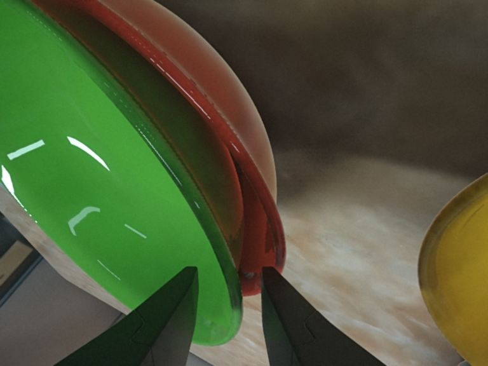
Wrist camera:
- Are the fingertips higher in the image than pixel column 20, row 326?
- Yes
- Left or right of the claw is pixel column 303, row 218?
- Right
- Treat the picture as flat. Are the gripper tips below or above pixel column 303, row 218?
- Below
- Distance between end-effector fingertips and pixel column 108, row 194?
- 4.7 inches
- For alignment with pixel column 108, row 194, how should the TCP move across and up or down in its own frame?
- 2.7 inches left; 0.9 inches down
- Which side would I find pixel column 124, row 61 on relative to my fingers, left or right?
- Left
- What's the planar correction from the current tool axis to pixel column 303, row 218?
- 1.4 inches right; 1.3 inches down
